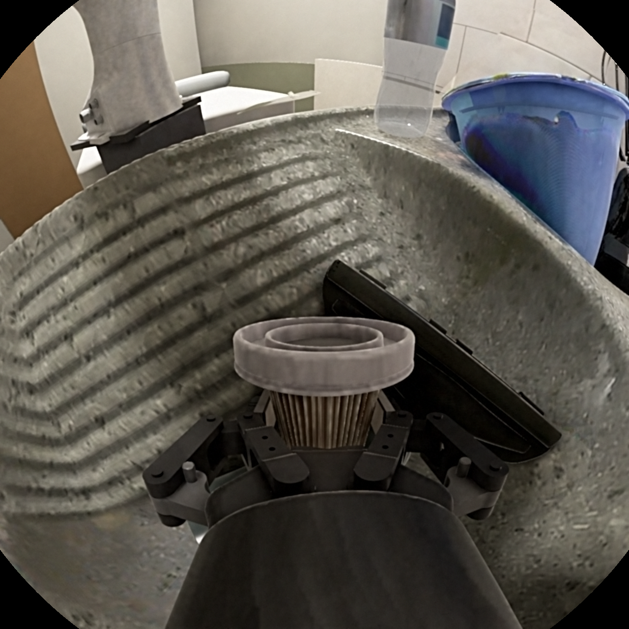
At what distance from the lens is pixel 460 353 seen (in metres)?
0.170

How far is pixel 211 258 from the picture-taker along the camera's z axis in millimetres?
198

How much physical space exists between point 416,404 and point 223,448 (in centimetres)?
13.8

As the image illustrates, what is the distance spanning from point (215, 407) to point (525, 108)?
35.1 cm

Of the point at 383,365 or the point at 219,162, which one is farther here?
the point at 219,162

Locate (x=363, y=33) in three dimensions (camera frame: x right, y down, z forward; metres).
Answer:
(0.161, -0.916, 0.527)

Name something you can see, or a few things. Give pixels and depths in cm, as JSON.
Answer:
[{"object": "pleated vacuum filter", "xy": [318, 357], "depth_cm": 10.3}, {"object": "clear plastic bottle", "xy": [425, 52], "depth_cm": 14.6}]

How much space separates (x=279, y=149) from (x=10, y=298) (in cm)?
28.6

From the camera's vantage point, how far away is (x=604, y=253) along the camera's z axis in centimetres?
20.8

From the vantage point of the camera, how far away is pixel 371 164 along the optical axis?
0.804 feet

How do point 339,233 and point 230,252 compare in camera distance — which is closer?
point 230,252

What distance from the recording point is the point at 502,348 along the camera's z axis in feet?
0.725

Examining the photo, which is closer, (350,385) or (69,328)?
(350,385)

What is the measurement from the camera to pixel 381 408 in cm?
13.9

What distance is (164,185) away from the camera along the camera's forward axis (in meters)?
0.181

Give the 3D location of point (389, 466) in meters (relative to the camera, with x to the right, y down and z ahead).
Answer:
(0.025, 0.050, 0.077)

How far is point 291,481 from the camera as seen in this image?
2.79 inches

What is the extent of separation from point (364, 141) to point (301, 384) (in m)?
0.248
